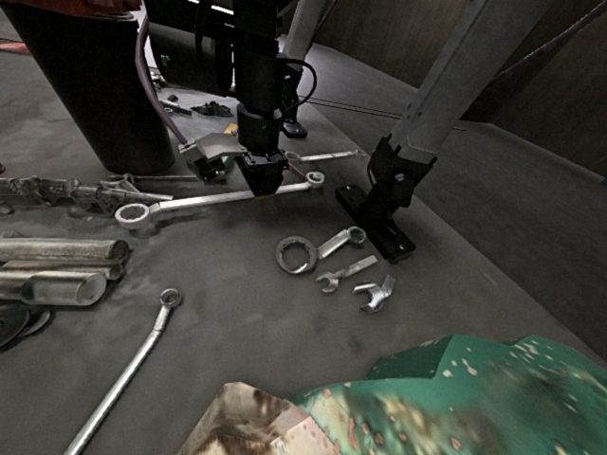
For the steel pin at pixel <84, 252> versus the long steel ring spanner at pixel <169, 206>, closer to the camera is the steel pin.
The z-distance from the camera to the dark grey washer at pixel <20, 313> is 17.6 centimeters.
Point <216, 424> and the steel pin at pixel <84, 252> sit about 23.3 centimeters from each other.
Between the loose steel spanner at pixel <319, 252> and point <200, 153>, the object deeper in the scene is the loose steel spanner at pixel <319, 252>.
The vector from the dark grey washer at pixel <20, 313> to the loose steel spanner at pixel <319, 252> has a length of 33.3 centimeters.
